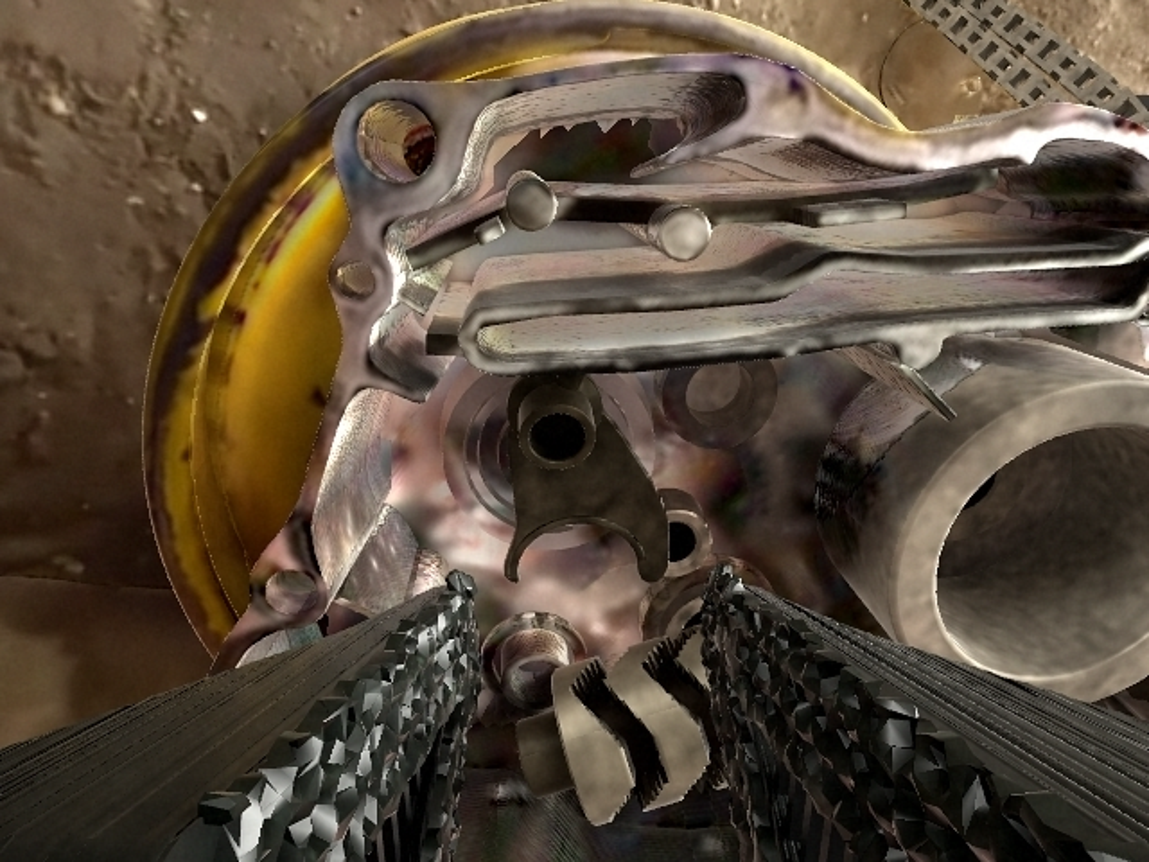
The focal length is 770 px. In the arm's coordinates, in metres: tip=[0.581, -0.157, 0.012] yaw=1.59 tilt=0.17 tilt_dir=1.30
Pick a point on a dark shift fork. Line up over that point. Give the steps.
Dark shift fork: pixel (584, 482)
Where the gripper would land: (545, 467)
Offset right in the image ≈ 0.010 m
Offset up in the image ≈ -0.008 m
Image right, in the arm's axes = (cos(yaw), sin(yaw)) = (cos(1.59), sin(1.59)) = (-0.019, 1.000)
Image up, in the arm's axes = (-sin(yaw), cos(yaw)) = (-1.000, -0.019)
Move = offset right * image right + offset up * image up = 0.010 * (-0.019, 1.000) + (-0.008) * (-1.000, -0.019) = (0.008, 0.010) m
Goal = tip + move = (0.581, -0.157) + (0.008, 0.010) = (0.589, -0.147) m
Distance to move = sqrt(0.008^2 + 0.010^2) = 0.013 m
Already lined up (within 0.02 m)? 0.013 < 0.02, so yes
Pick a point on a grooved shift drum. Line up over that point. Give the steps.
Grooved shift drum: pixel (652, 740)
Where the gripper would land: (545, 467)
Offset right in the image ≈ 0.021 m
Offset up in the image ≈ -0.061 m
Image right, in the arm's axes = (cos(yaw), sin(yaw)) = (cos(1.59), sin(1.59)) = (-0.019, 1.000)
Image up, in the arm's axes = (-sin(yaw), cos(yaw)) = (-1.000, -0.019)
Move = offset right * image right + offset up * image up = 0.021 * (-0.019, 1.000) + (-0.061) * (-1.000, -0.019) = (0.061, 0.022) m
Goal = tip + move = (0.581, -0.157) + (0.061, 0.022) = (0.642, -0.135) m
Distance to move = sqrt(0.061^2 + 0.022^2) = 0.065 m
Already lined up (within 0.02 m)? 0.065 >= 0.02, so no
